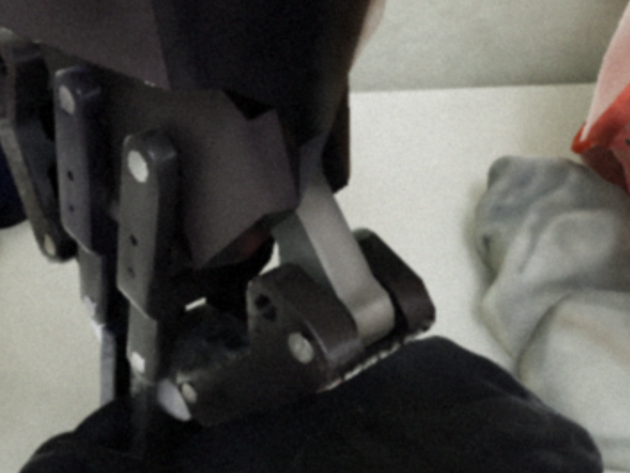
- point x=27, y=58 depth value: 8.3 inches
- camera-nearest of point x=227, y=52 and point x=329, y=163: point x=227, y=52
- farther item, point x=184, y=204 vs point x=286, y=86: point x=184, y=204
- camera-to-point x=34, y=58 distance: 8.3 inches
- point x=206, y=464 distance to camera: 9.7 inches
